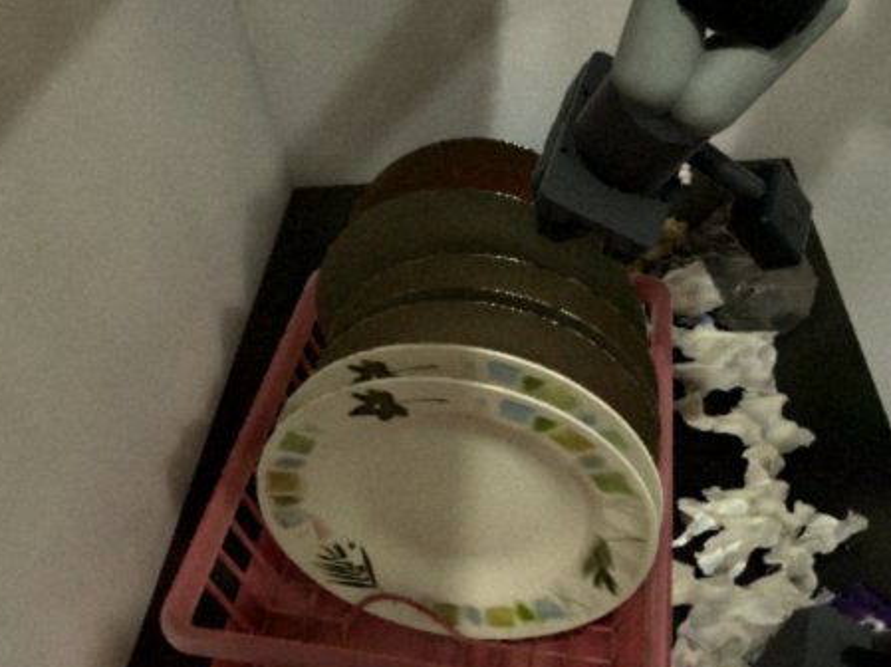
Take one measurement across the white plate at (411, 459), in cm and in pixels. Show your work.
Physical span ≈ 24.3 cm
Edge pixels: (264, 449), (654, 561)
Span in the image = √((654 - 264)² + (561 - 449)²) = 406 px
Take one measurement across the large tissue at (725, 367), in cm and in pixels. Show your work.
Physical span ≈ 5.2 cm
Edge pixels: (725, 331), (725, 390)
Span in the image = 390 - 331 = 59 px
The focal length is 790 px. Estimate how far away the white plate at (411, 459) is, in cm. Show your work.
Depth = focal length × physical span / span in the image = 790 × 24.3 / 406 = 47.3 cm
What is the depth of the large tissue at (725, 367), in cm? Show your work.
Depth = focal length × physical span / span in the image = 790 × 5.2 / 59 = 69.6 cm
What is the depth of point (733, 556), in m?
0.575
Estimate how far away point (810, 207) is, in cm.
42.1
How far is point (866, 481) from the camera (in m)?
0.625
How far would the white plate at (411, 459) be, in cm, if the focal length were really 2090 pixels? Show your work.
Depth = focal length × physical span / span in the image = 2090 × 24.3 / 406 = 125.1 cm
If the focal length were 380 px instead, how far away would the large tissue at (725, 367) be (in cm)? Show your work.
Depth = focal length × physical span / span in the image = 380 × 5.2 / 59 = 33.5 cm
